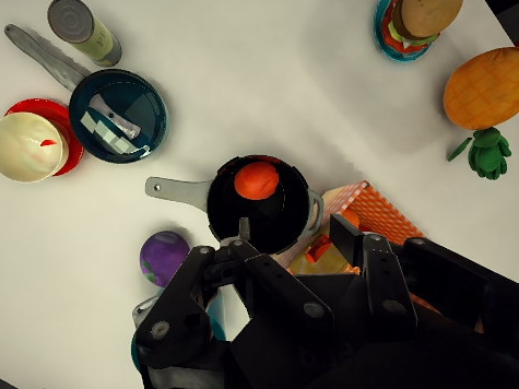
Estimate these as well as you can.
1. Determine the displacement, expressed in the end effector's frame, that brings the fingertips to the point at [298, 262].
right by 26 mm, then down by 65 mm, then forward by 45 mm
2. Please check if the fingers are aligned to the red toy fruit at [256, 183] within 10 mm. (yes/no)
no
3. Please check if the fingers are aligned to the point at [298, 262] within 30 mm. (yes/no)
no
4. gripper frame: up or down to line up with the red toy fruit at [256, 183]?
up
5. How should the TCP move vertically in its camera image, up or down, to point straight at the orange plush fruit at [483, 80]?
up
